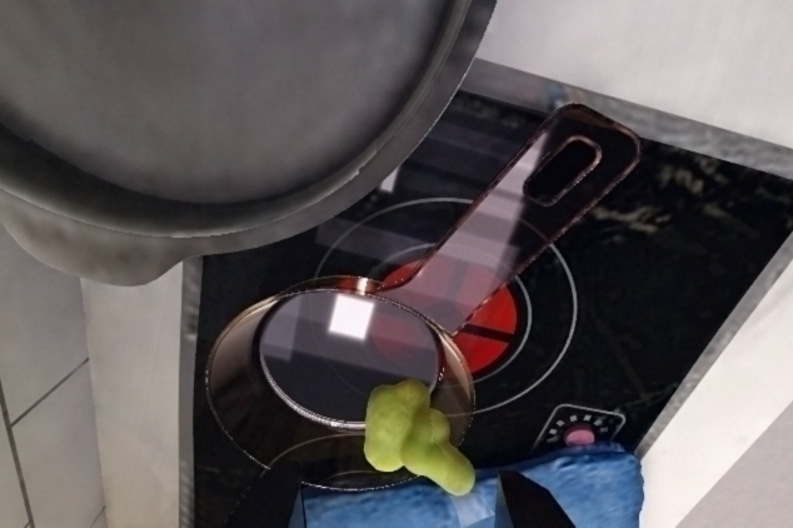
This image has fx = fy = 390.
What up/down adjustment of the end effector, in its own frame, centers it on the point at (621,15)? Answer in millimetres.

112 mm up

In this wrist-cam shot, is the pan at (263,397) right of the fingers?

No

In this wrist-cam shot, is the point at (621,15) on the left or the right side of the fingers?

Right

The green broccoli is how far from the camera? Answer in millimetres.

Roughly 131 mm

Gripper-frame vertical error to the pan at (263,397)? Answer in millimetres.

14 mm down

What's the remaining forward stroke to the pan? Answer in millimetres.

Roughly 54 mm

